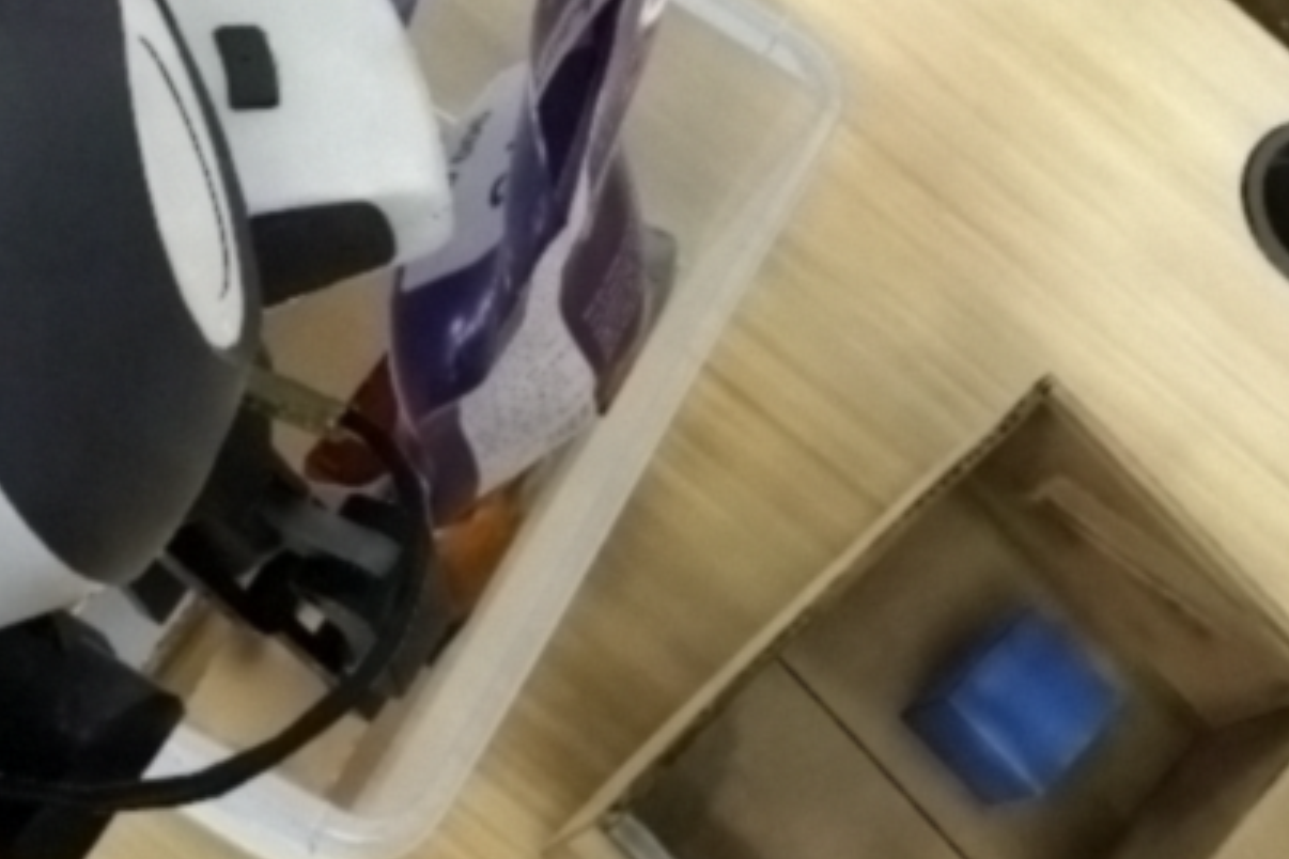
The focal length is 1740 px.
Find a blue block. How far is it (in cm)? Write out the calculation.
Pixel: (1002, 713)
Edge pixels: (952, 770), (1073, 649)
Apparent size = √((1073 − 952)² + (770 − 649)²) = 171 px
Physical size ≈ 6.7 cm
Distance = focal length × physical size ÷ apparent size = 1740 × 6.7 ÷ 171 = 68.2 cm
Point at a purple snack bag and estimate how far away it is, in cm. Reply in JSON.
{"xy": [476, 363], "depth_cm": 49.6}
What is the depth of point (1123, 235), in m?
0.783
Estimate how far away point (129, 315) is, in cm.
19.5
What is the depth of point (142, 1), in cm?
22.7
